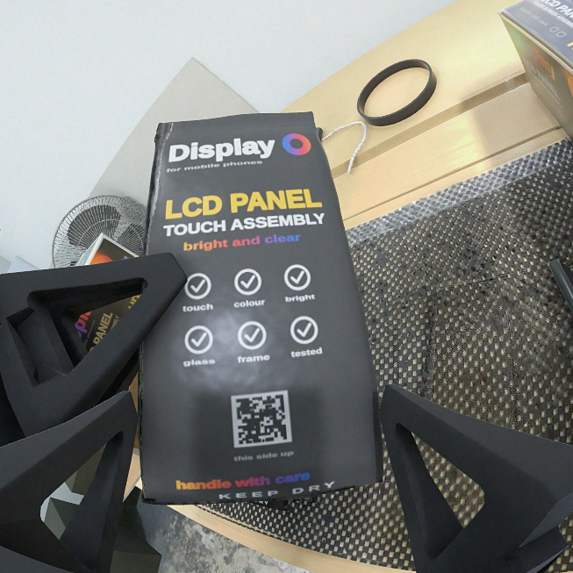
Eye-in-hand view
Q: Does the extended centerline of the gripper come within 2cm of the point at (350, 388)? True or false?
A: False
Q: What three-part shift, in the hand's frame, reaches the dark grey pen at (560, 273)? In cm, please. Round it.
A: right: 21 / up: 3 / forward: 6
Q: How far ahead along the tool axis is the point at (350, 388) from the TCP? In cm, please. Round it.
A: 1
Q: What's the spacing between the jaw tips and the point at (192, 361)? In cm, please. Round it.
A: 3
Q: how far from the packet at (287, 372) are the gripper tips right now
In cm, please. Round it.
A: 2
Q: Based on this wrist cam shot, is the point at (318, 333) left of where the TCP is now? True or false?
A: False
